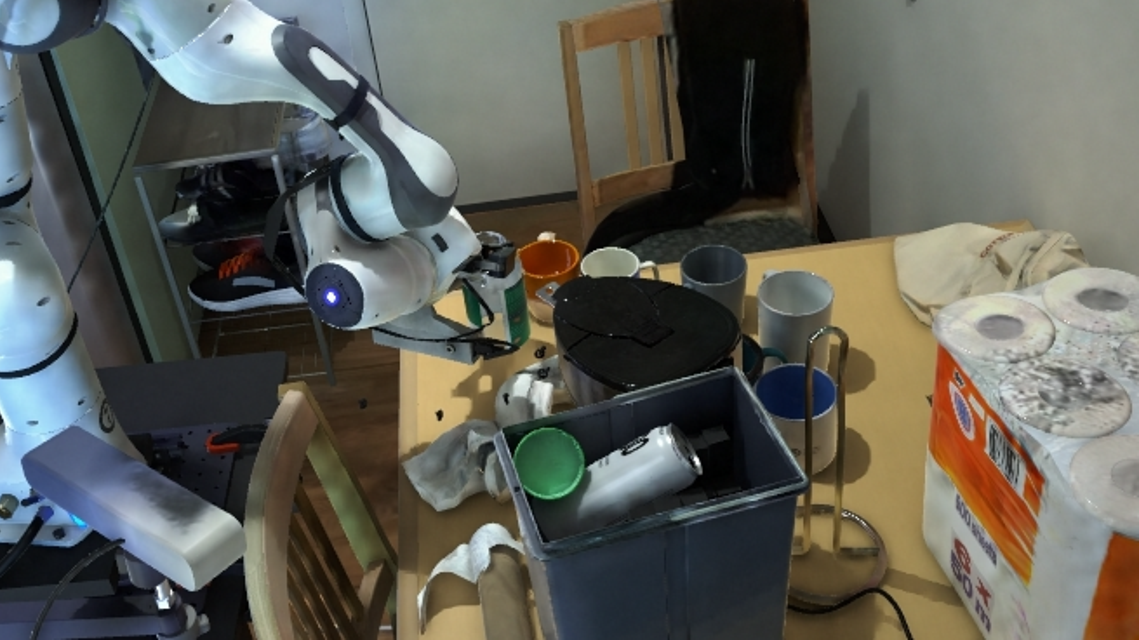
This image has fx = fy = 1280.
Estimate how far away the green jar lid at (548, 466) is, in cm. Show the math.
Real size ≈ 6.0 cm
Opposite edges: (548, 427), (548, 499)
Size in the image = 499 - 427 = 72 px
Depth = focal length * real size / size in the image = 1280 * 6.0 / 72 = 106.7 cm
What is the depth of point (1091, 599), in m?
1.060
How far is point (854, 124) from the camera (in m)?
2.667
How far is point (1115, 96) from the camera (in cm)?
151.9
